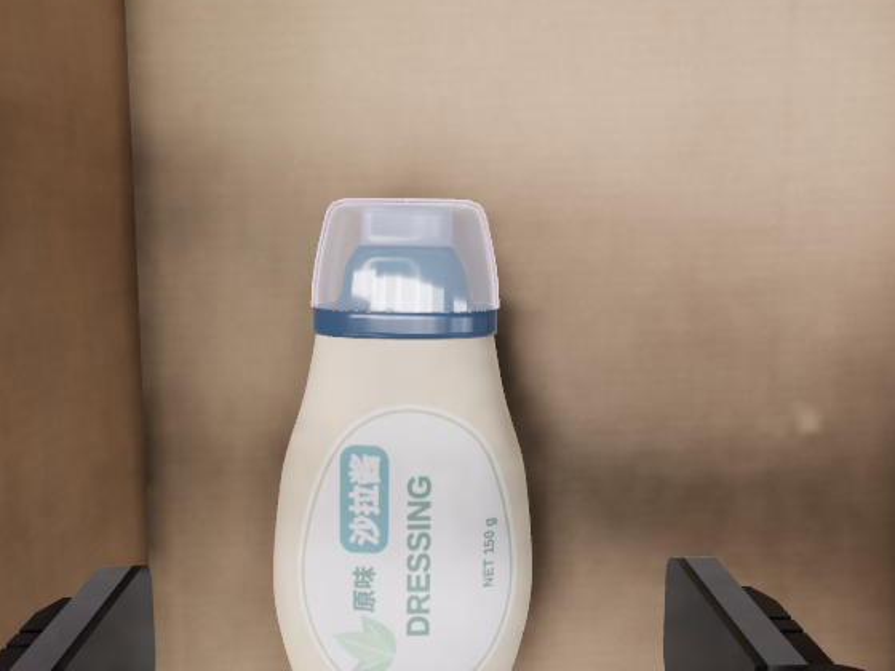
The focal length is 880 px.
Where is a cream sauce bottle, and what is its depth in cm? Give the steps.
Position in the image: (408, 462)
Edges: (278, 502), (529, 502)
Size in pixels = 529 − 278 = 251 px
Real size ≈ 6.9 cm
Distance = focal length × real size ÷ size in pixels = 880 × 6.9 ÷ 251 = 24.2 cm
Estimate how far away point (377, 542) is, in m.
0.233
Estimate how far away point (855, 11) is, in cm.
26.0
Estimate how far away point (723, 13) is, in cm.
25.8
